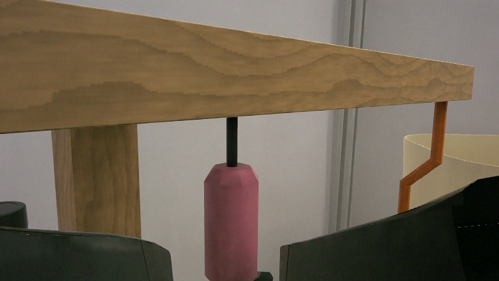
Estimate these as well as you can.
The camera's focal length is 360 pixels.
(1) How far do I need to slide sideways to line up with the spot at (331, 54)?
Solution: 2.6 cm to the right, roughly.
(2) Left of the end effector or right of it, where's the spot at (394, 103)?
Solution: That's right.
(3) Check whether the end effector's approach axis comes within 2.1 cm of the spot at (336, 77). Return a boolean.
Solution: False
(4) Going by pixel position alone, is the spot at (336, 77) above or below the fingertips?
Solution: In the picture, the spot at (336, 77) is above the fingertips.
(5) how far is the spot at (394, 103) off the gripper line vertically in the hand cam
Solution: Move 1.1 cm up.
